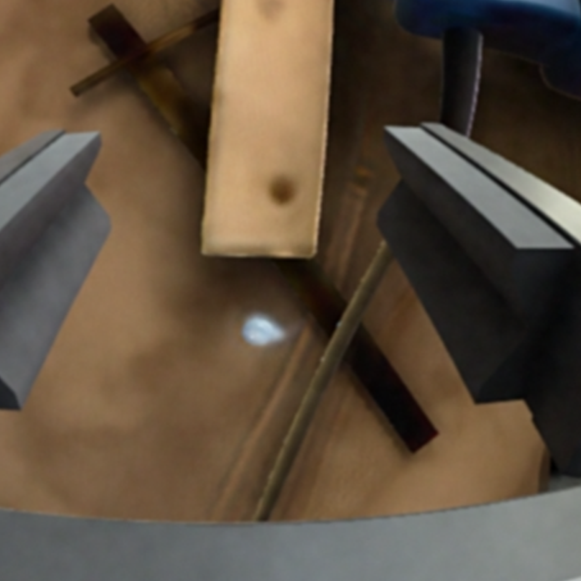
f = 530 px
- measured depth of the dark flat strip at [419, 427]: 17.3 cm
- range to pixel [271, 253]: 15.2 cm
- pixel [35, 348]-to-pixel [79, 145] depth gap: 2.2 cm
